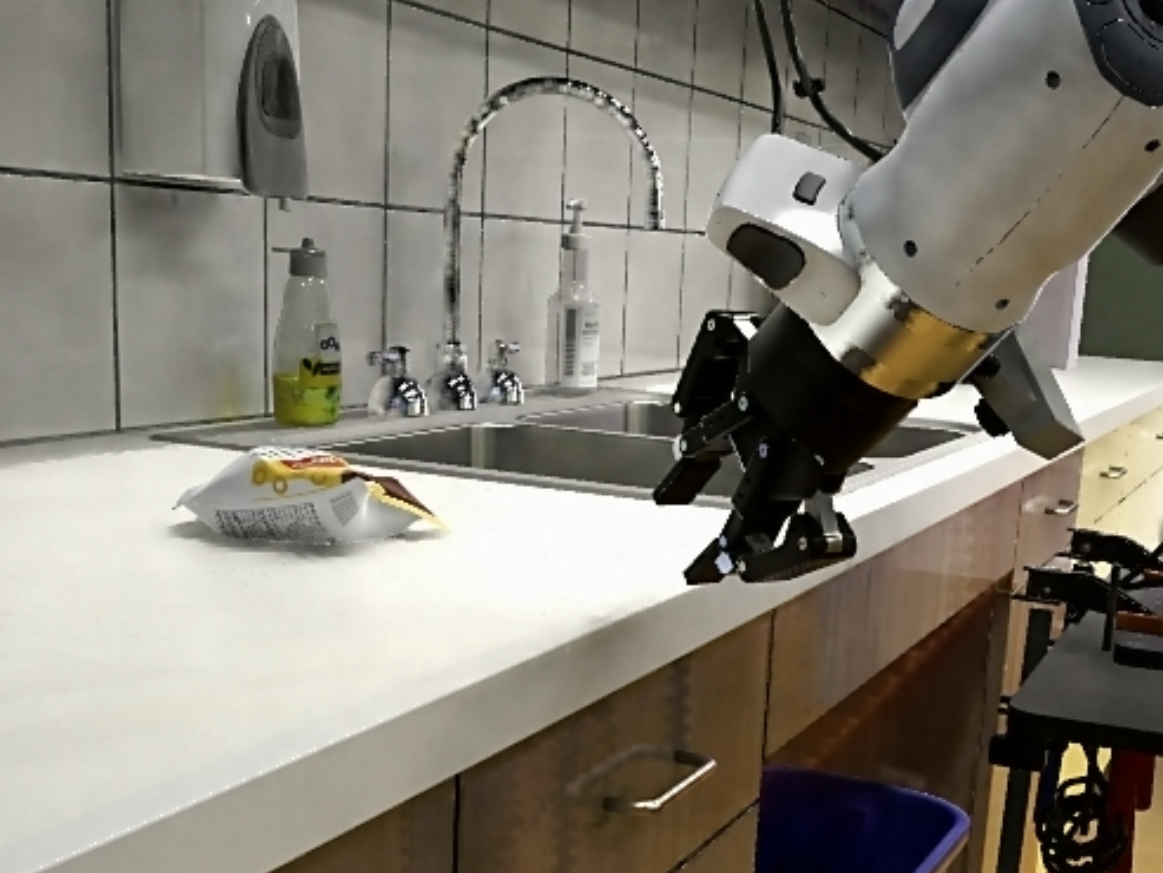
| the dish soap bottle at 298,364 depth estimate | 1.4 metres. |
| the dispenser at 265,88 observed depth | 1.3 metres. |
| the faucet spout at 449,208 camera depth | 1.7 metres. |
